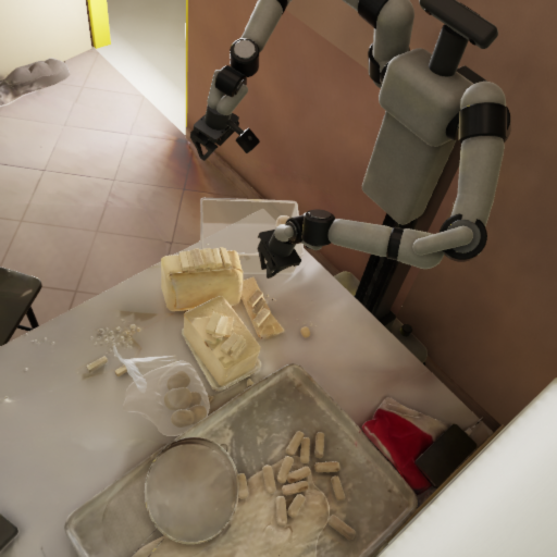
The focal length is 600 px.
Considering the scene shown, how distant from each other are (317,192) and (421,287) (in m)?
0.570

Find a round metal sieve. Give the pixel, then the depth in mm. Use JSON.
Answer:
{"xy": [196, 495], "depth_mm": 1226}

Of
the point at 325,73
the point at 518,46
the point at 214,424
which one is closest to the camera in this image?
the point at 214,424

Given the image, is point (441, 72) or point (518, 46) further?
point (518, 46)

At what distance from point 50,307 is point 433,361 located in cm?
149.8

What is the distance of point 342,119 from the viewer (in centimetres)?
209.7

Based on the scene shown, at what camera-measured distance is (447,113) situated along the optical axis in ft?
4.103

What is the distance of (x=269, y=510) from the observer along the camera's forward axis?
4.035ft

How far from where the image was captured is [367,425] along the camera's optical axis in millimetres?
1324

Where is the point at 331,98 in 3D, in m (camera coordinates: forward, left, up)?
(2.090, -0.183, 0.625)

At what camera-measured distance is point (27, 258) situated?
2.464 metres

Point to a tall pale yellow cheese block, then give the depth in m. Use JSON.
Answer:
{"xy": [193, 292], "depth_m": 1.438}

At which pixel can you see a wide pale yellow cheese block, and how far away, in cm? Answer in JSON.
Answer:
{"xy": [225, 370], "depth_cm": 133.3}

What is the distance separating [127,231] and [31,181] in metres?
0.531

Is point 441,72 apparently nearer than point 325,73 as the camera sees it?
Yes

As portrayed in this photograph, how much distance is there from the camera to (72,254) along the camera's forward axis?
2.506 metres

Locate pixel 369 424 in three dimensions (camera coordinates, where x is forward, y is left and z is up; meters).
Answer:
(1.326, -0.200, -0.322)

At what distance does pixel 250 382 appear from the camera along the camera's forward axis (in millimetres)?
1402

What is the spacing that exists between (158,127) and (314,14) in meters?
1.312

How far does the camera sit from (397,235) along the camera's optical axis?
1.168m

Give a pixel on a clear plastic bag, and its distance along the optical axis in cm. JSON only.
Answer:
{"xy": [153, 378], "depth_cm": 128.6}
